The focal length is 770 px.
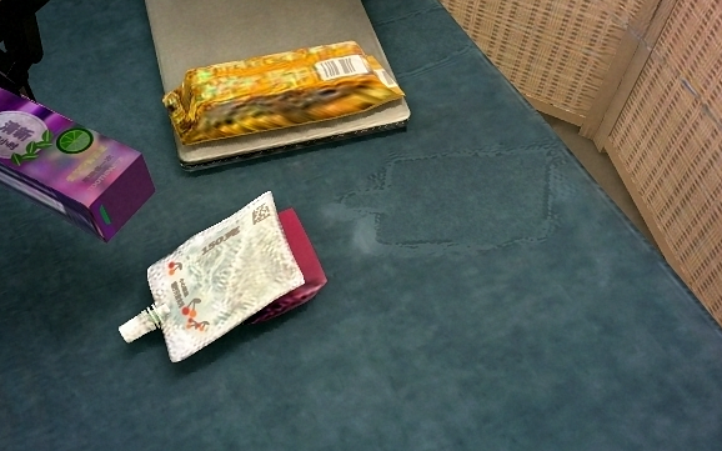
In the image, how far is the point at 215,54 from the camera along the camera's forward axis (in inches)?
28.70

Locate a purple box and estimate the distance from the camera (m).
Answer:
(90,169), 0.511 m

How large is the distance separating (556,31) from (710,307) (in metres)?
0.602

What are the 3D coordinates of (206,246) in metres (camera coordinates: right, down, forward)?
(-0.119, 0.016, 0.589)

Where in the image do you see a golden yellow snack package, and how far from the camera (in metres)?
[326, 93], 0.661 metres

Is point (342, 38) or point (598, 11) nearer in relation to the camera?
point (342, 38)

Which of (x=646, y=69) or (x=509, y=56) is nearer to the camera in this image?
(x=646, y=69)

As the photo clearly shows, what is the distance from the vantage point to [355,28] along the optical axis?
2.491 ft

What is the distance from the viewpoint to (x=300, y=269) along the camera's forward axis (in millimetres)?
602

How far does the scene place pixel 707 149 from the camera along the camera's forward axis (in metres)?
1.319

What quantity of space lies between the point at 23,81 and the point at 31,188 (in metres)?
0.083

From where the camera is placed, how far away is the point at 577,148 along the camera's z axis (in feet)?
5.516

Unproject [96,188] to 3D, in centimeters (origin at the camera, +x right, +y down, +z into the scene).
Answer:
(-17.4, -2.5, 50.2)

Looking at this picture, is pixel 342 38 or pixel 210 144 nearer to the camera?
pixel 210 144

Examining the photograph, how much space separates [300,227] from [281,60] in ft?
0.500

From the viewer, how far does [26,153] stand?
51.5 cm

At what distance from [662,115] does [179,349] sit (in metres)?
1.155

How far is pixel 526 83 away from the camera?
166.3 cm

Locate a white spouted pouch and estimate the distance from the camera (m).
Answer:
(207, 295), 0.569 m

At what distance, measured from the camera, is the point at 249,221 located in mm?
599
